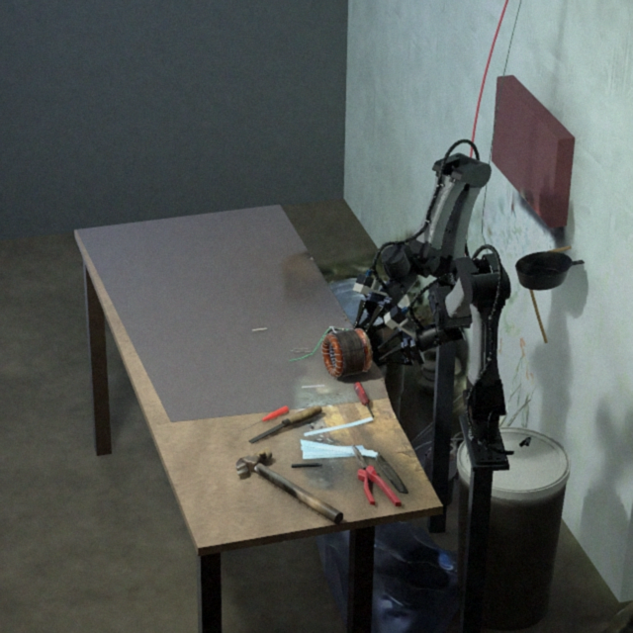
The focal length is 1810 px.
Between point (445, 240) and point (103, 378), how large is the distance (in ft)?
3.92

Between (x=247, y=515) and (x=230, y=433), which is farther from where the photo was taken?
(x=230, y=433)

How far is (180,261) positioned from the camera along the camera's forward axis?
4.88m

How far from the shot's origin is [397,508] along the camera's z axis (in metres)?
3.94

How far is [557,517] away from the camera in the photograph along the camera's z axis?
4562 mm

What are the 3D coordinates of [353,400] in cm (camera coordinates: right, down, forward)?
(8.8, 19.9, 430.3)

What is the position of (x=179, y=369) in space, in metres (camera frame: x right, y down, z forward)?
(-0.334, 0.129, 4.410)

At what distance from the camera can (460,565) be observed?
4689mm

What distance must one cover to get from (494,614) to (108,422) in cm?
132.2

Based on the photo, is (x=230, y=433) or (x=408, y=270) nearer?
(x=230, y=433)

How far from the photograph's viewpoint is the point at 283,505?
3.94 m

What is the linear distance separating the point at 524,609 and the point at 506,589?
9.0cm

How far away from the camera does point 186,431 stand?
4181 millimetres

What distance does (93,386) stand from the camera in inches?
205.54

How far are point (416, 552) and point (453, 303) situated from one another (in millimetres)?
949

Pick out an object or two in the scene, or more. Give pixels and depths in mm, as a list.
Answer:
- copper wound stator (347, 356): 4325 mm
- red handled pliers (364, 476): 4010 mm
- black round pot (549, 270): 4760 mm
- hammer (256, 467): 4024 mm

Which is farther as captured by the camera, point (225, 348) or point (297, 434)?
point (225, 348)

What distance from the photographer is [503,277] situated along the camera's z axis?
400.0 cm
